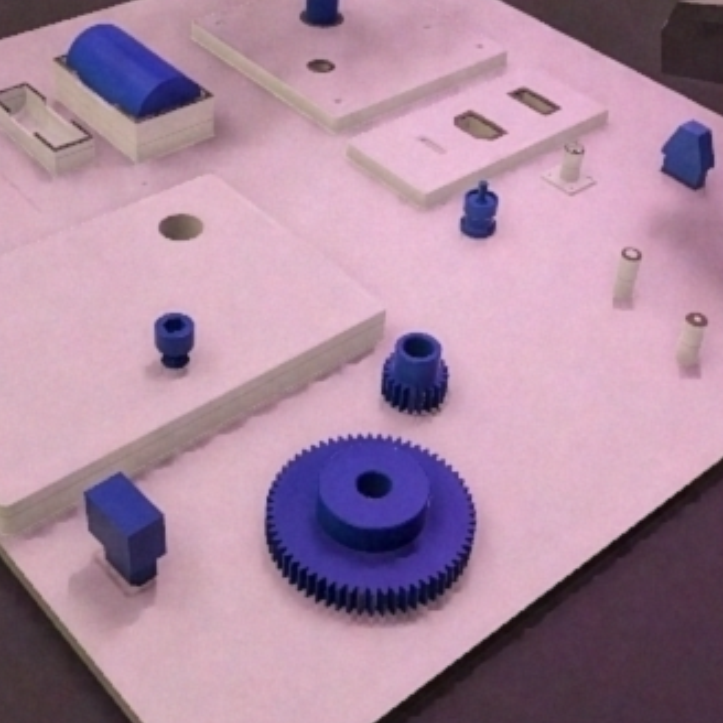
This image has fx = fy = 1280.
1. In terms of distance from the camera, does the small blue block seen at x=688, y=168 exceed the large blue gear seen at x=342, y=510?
Yes
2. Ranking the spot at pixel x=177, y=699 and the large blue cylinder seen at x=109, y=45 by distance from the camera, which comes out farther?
The large blue cylinder seen at x=109, y=45
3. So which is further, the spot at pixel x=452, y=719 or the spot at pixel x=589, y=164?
The spot at pixel x=589, y=164
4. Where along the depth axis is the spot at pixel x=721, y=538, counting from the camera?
About 406 millimetres
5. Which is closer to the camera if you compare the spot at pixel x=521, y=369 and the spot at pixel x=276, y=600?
The spot at pixel x=276, y=600
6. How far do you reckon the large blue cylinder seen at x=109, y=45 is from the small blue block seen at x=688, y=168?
About 253 millimetres
